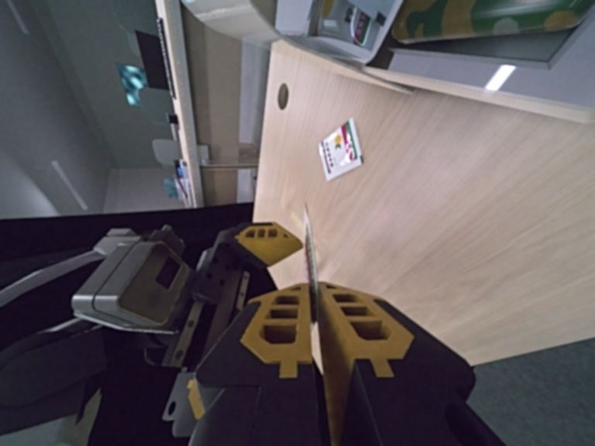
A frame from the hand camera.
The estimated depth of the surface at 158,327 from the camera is 13.0 cm.
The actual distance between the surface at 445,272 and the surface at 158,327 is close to 28.2 cm.
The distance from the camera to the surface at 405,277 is 24.0 cm.
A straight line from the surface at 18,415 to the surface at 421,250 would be 38.2 cm long.
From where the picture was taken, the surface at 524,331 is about 15.9 cm away.
